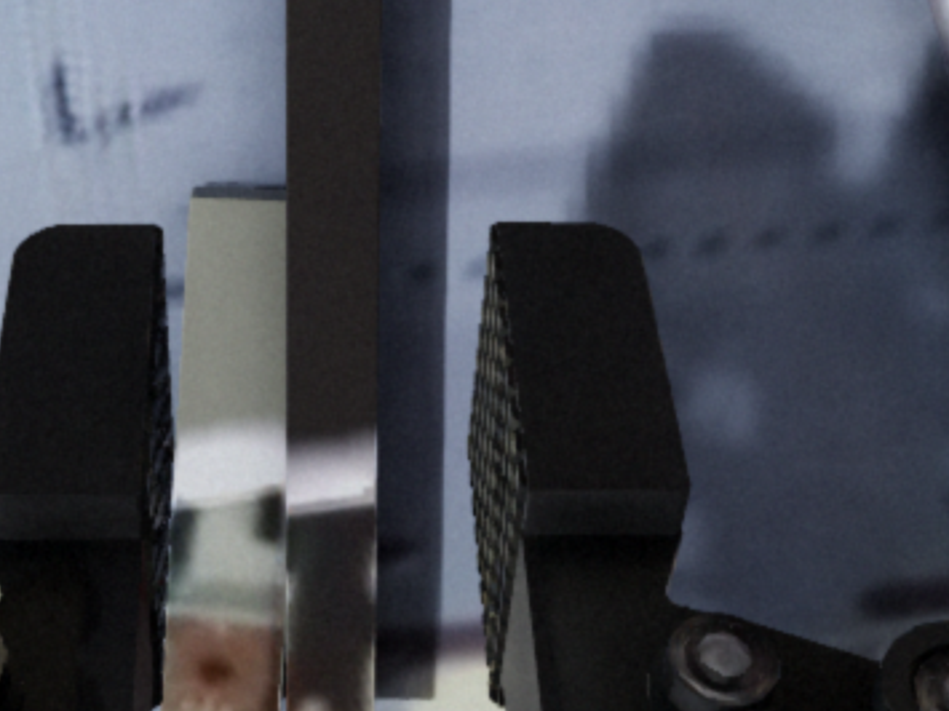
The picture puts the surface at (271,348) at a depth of 0.16 m.
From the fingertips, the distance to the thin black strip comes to 0.06 m.
